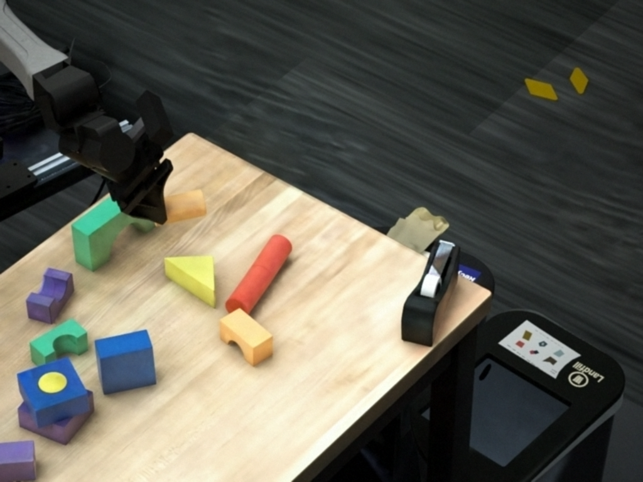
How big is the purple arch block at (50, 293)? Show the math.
Actual size ≈ 8.5 cm
Opposite edges: (33, 319), (66, 271)
Size in pixels = √((66 − 33)² + (319 − 271)²) = 58 px
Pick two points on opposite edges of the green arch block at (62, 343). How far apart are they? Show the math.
Actual size ≈ 8.8 cm
Opposite edges: (32, 361), (86, 330)
Size in pixels = √((86 − 32)² + (361 − 330)²) = 62 px
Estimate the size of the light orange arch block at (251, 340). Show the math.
Actual size ≈ 8.6 cm
Opposite edges: (223, 317), (269, 356)
Size in pixels = √((269 − 223)² + (356 − 317)²) = 60 px
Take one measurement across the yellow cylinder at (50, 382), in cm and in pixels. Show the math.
Actual size ≈ 3.8 cm
Opposite edges: (38, 382), (66, 382)
Size in pixels = 66 − 38 = 28 px
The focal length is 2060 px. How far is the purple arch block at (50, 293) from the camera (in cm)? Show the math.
Depth = focal length × actual size ÷ size in pixels = 2060 × 8.5 ÷ 58 = 301.9 cm
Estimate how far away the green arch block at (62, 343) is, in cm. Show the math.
Depth = focal length × actual size ÷ size in pixels = 2060 × 8.8 ÷ 62 = 292.4 cm
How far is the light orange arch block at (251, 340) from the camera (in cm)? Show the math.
Depth = focal length × actual size ÷ size in pixels = 2060 × 8.6 ÷ 60 = 295.3 cm
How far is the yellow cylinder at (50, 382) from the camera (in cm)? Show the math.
Depth = focal length × actual size ÷ size in pixels = 2060 × 3.8 ÷ 28 = 279.6 cm
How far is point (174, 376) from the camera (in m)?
2.919
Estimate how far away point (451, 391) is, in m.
3.138
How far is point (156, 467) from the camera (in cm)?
279.5
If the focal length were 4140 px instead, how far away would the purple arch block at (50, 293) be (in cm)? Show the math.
Depth = focal length × actual size ÷ size in pixels = 4140 × 8.5 ÷ 58 = 606.7 cm
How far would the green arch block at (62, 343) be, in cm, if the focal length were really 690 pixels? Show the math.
Depth = focal length × actual size ÷ size in pixels = 690 × 8.8 ÷ 62 = 97.9 cm
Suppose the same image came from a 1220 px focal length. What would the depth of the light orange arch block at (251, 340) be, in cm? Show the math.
Depth = focal length × actual size ÷ size in pixels = 1220 × 8.6 ÷ 60 = 174.9 cm
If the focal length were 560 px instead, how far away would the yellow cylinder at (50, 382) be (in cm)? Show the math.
Depth = focal length × actual size ÷ size in pixels = 560 × 3.8 ÷ 28 = 76.0 cm
